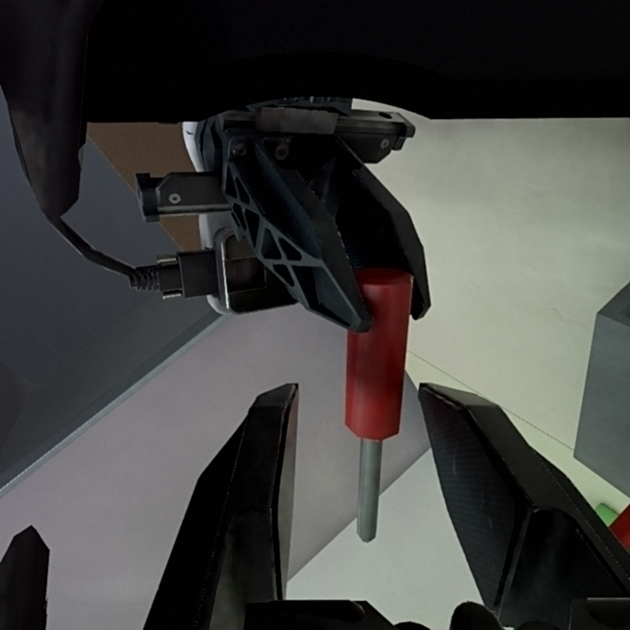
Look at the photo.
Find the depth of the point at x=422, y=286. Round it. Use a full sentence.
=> The range from the camera to the point at x=422, y=286 is 0.11 m.
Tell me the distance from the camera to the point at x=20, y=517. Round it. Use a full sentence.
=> The depth at the point at x=20, y=517 is 0.55 m.
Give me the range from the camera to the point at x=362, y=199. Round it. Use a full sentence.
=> Measured from the camera, the point at x=362, y=199 is 0.12 m away.
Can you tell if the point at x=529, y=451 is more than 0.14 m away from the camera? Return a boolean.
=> false
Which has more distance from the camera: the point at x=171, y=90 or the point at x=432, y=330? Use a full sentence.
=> As for the point at x=432, y=330 and the point at x=171, y=90, the farther away is the point at x=432, y=330.
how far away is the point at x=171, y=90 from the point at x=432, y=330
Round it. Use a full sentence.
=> The direct distance between the point at x=432, y=330 and the point at x=171, y=90 works out to 0.46 m.
